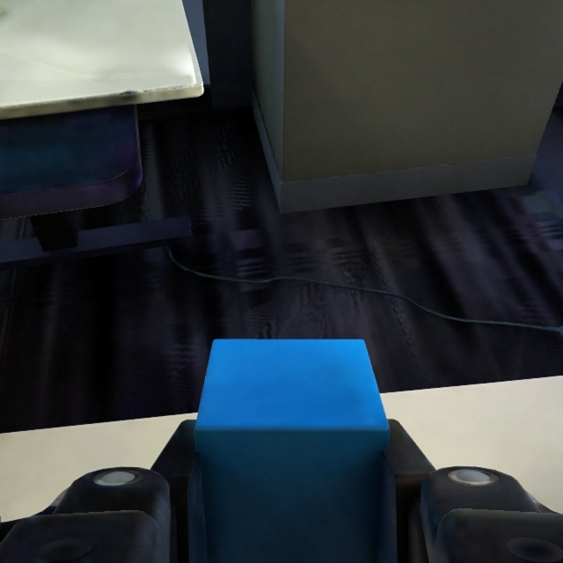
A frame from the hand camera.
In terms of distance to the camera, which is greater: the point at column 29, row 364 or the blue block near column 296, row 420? The point at column 29, row 364
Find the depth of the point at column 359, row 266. 5.0 ft
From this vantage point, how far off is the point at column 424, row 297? 4.8 ft
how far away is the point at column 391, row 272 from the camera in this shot 5.0 ft
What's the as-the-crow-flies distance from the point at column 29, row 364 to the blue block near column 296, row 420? 4.5 ft
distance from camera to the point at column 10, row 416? 4.1 ft
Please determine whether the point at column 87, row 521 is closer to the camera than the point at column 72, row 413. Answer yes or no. Yes
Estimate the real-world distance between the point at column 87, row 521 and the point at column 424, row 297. 4.8 ft
